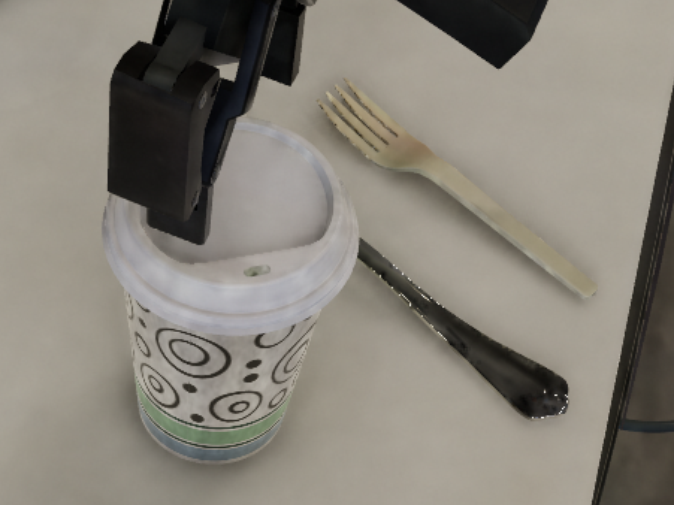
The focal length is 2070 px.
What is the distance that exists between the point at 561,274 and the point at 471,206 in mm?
49

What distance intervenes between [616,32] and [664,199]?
8.2 cm

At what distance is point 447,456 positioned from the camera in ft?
2.718

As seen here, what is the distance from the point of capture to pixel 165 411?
791mm

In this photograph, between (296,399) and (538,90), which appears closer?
(296,399)

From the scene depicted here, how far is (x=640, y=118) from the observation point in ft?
3.106

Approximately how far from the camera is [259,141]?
75.1 cm

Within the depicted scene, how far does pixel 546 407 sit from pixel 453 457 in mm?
46

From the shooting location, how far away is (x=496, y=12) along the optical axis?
544mm

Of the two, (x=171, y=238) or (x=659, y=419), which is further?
(x=659, y=419)

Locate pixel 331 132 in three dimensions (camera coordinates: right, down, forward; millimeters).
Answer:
(-3, -54, 924)

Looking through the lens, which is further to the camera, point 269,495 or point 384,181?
point 384,181

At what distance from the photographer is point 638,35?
0.978 m

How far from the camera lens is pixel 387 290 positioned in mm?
875

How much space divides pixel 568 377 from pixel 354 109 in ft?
0.524

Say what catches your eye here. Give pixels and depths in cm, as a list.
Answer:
- beige utensil (395,159): 91.3 cm

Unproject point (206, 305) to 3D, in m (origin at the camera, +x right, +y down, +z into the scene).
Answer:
(-0.045, 0.018, 0.715)

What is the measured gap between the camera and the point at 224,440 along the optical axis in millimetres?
797
